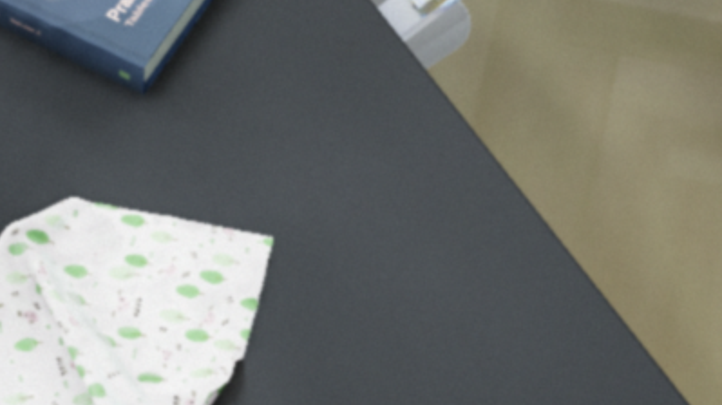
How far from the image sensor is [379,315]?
235.7 centimetres

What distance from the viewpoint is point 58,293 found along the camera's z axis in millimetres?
2326

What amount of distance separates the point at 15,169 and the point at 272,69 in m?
0.242

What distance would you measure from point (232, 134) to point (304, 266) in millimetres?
144

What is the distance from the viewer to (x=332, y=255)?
93.92 inches

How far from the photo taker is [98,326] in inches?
91.80

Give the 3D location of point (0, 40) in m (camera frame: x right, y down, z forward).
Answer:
(-0.313, -0.141, 2.486)

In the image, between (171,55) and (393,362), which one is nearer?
(393,362)

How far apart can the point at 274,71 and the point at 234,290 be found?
22.5 cm

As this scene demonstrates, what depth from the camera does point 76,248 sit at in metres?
2.373

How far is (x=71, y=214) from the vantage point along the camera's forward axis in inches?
93.93

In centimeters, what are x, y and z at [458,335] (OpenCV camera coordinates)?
(8.0, 10.9, 235.1)

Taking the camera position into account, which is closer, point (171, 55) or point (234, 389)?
point (234, 389)

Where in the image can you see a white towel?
[143,315]

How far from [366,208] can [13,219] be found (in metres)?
0.295

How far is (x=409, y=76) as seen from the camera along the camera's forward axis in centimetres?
248.9

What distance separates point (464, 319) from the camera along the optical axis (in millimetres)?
2359
